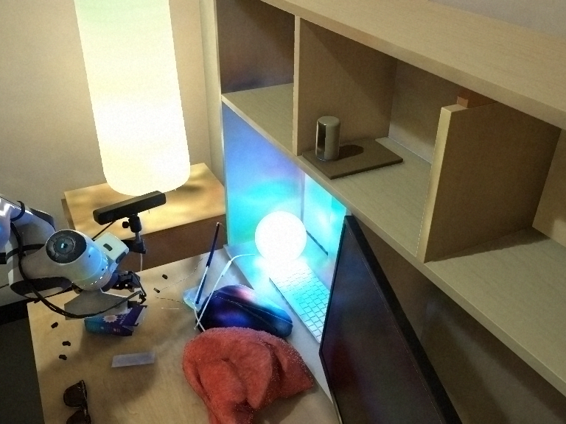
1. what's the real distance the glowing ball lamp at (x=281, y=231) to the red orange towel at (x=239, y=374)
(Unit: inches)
18.1 inches
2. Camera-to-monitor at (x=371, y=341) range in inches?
30.4 inches
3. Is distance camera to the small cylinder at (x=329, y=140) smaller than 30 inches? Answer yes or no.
no
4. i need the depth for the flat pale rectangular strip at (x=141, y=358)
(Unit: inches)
48.8 inches
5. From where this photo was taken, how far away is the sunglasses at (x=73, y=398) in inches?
45.0 inches
